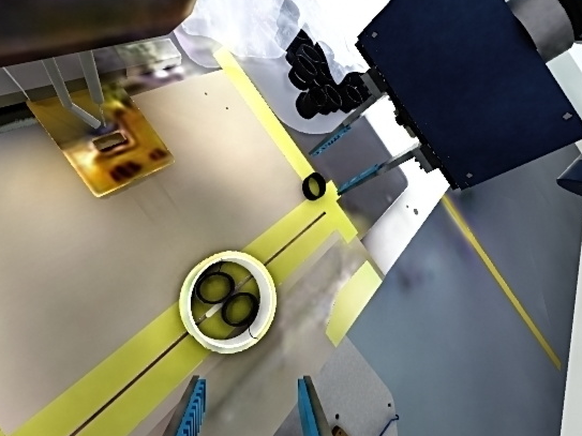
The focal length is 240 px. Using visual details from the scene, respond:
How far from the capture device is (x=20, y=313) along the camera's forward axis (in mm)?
144

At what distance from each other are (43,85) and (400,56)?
11.46 inches

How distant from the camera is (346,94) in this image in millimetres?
375

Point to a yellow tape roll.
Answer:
[268,303]

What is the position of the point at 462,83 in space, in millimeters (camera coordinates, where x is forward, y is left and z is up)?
(202, -124, 100)

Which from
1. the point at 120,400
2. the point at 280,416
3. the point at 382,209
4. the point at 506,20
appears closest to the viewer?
the point at 120,400

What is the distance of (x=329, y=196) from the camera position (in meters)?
0.337

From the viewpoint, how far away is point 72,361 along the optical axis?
0.501 feet

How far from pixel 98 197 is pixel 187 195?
0.252 feet

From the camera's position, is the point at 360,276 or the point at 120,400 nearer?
the point at 120,400

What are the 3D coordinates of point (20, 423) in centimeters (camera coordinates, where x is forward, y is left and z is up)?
(13.1, 18.2, -13.8)

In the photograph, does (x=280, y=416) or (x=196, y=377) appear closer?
(x=196, y=377)

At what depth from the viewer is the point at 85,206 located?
0.183 metres

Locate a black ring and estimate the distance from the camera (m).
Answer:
(230, 299), 0.215 m

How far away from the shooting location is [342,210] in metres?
0.342

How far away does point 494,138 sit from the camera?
0.208m

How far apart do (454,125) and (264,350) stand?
0.851ft

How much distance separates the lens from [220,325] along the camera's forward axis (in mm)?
215

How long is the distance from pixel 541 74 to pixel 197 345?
0.325m
